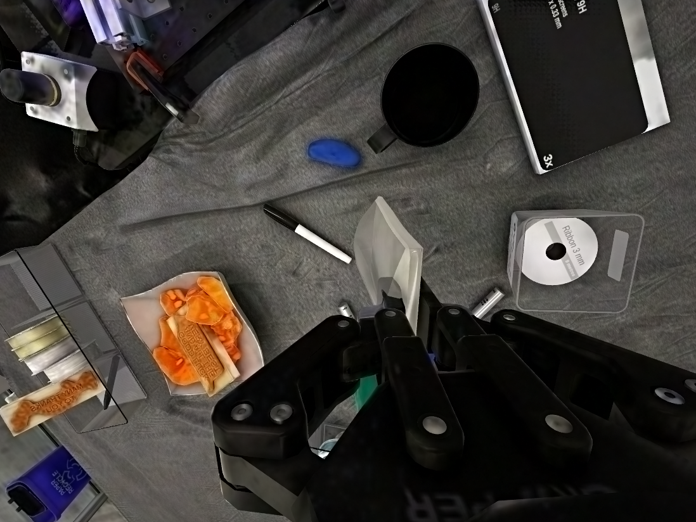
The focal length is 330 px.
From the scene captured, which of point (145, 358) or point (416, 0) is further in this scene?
point (145, 358)

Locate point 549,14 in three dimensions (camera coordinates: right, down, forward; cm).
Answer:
(19.3, -23.8, 31.0)

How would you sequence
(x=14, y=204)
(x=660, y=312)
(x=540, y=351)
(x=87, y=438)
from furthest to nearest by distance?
(x=14, y=204), (x=87, y=438), (x=660, y=312), (x=540, y=351)

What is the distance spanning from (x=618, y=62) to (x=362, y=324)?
15.08 inches

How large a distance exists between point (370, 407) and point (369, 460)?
1.5 cm

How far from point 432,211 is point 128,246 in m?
0.467

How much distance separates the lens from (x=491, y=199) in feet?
1.291

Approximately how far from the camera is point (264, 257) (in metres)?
0.476

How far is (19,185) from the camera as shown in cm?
138.5

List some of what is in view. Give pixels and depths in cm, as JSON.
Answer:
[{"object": "ribbon roll", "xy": [38, 329], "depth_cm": 51.9}, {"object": "clear case", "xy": [24, 298], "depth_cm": 57.1}, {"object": "stop button box", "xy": [50, 95], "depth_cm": 37.1}, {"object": "flat box", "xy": [570, 67], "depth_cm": 32.2}, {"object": "black cup", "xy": [439, 90], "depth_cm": 33.9}]

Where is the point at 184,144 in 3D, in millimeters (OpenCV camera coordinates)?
(-222, -159, 433)

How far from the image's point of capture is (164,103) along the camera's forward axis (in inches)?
14.93

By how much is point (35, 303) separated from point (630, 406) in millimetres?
805

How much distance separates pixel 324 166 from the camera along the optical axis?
0.415 meters

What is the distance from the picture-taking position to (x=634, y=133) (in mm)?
333

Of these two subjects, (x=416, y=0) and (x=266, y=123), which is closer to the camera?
(x=416, y=0)

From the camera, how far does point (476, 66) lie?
352mm

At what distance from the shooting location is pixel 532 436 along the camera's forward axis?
0.230 feet
